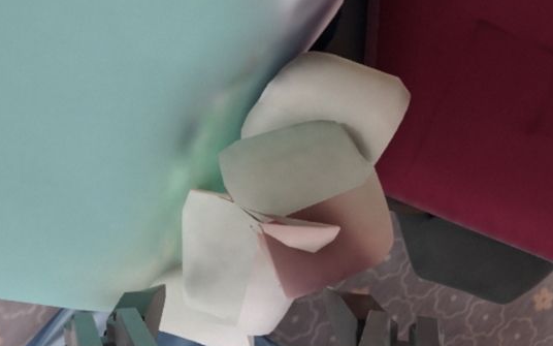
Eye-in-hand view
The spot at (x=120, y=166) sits 9.0 in from the camera.
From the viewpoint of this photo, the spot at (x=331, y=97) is 9.4 in away.
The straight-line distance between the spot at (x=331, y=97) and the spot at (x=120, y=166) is 4.0 in.
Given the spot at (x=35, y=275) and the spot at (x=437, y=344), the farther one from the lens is the spot at (x=35, y=275).
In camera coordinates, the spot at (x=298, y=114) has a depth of 9.6 in.
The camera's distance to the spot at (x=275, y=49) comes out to 9.6 in.
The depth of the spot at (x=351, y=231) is 8.3 in.
